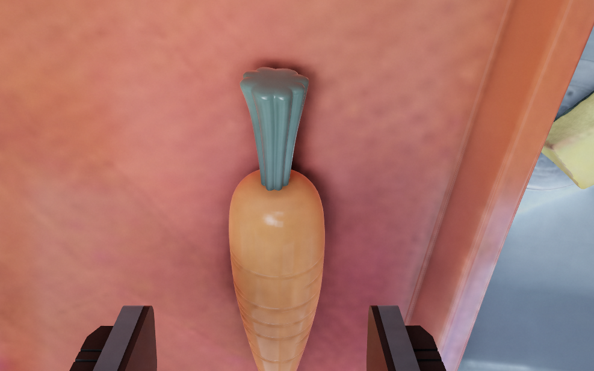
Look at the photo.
What's the camera depth reading for the carrot at (260, 266)? Roughly is fine. 21 cm.
What depth does the camera see the point at (105, 148) at? Roughly is fine. 22 cm.
Looking at this photo, what's the depth of the point at (401, 183)? Roughly is fine. 23 cm.
At what distance from the camera does the point at (182, 144) appear? Roughly is fine. 22 cm.
